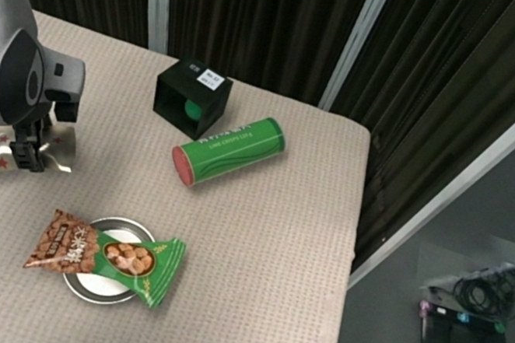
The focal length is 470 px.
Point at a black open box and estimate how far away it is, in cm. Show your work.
Location: (188, 70)
Edges: (161, 73), (221, 116)
Span in pixels = √((221 - 161)² + (116 - 73)²) = 74 px
Real span ≈ 13.8 cm
Distance from the camera = focal length · real span / span in pixels = 470 · 13.8 / 74 = 87.6 cm
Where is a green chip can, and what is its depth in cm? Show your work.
Location: (214, 148)
Edges: (189, 164), (283, 130)
Span in pixels = √((283 - 189)² + (164 - 130)²) = 100 px
Real span ≈ 18.2 cm
Distance from the camera = focal length · real span / span in pixels = 470 · 18.2 / 100 = 85.5 cm
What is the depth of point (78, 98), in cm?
63.8
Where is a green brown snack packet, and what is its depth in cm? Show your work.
Location: (73, 246)
Edges: (42, 234), (174, 275)
Span in pixels = √((174 - 42)² + (275 - 234)²) = 138 px
Real span ≈ 20.3 cm
Distance from the camera = focal length · real span / span in pixels = 470 · 20.3 / 138 = 69.1 cm
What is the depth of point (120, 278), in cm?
69.7
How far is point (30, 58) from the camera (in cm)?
51.7
